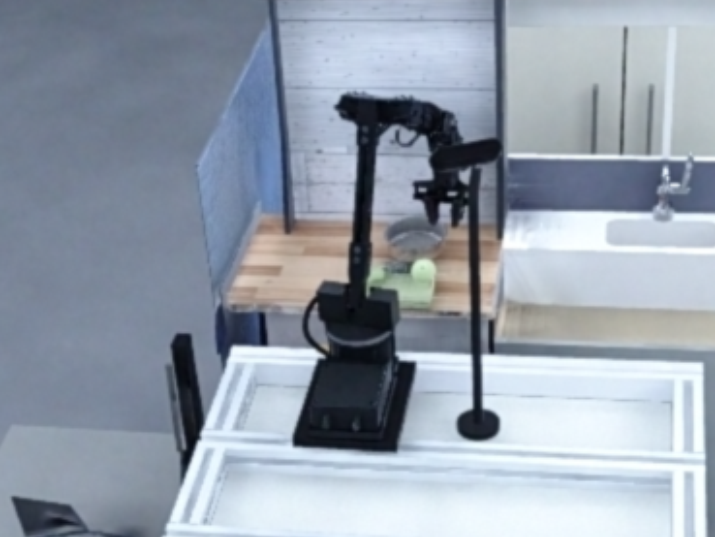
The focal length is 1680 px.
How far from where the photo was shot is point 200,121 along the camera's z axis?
166.81 inches

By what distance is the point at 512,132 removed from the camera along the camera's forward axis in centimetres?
321.5

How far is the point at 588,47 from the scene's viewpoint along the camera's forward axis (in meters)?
3.101

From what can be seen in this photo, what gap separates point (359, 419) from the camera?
7.111ft

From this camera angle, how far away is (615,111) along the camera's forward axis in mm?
3159

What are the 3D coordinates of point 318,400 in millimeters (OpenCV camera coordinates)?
(-51, 172, 2187)

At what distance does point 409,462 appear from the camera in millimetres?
2186

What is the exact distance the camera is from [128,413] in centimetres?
319.6

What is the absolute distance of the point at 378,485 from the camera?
2.200 m

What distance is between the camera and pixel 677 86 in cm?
311.4
